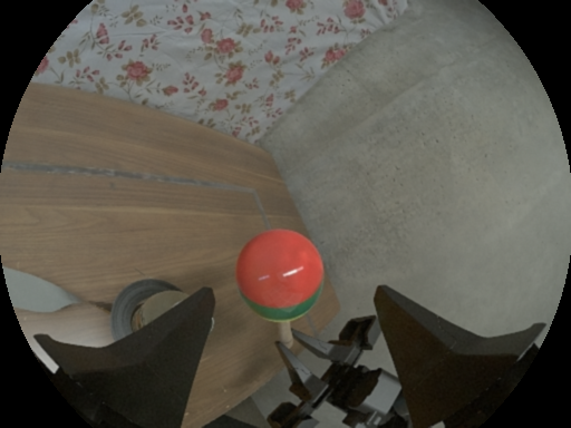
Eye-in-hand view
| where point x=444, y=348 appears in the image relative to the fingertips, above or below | below |
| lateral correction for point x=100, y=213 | left |
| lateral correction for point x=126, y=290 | left |
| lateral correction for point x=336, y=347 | right |
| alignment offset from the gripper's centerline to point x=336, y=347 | right by 5 centimeters, down by 14 centimeters |
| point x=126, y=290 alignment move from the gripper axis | left by 21 centimeters, down by 9 centimeters |
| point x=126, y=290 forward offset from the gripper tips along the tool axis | 8 centimeters |
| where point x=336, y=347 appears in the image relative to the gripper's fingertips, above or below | below |
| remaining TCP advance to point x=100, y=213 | 15 centimeters |
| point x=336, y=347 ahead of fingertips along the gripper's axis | 6 centimeters |
